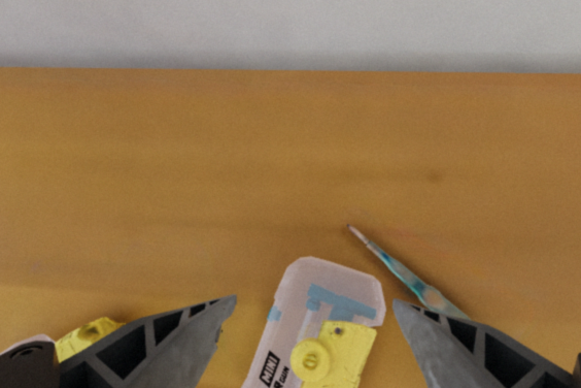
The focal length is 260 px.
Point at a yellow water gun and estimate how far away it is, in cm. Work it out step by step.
Pixel: (316, 386)
Opposite edges: (261, 336), (361, 371)
Size in pixels = sqrt((361 - 261)^2 + (371 - 336)^2) = 106 px
True size: about 5.5 cm
Depth = focal length * true size / size in pixels = 260 * 5.5 / 106 = 13.5 cm
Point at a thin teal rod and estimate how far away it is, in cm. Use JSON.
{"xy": [420, 290], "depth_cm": 15.0}
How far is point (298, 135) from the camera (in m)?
0.168
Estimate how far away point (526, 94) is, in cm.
16.0
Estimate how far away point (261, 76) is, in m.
0.171
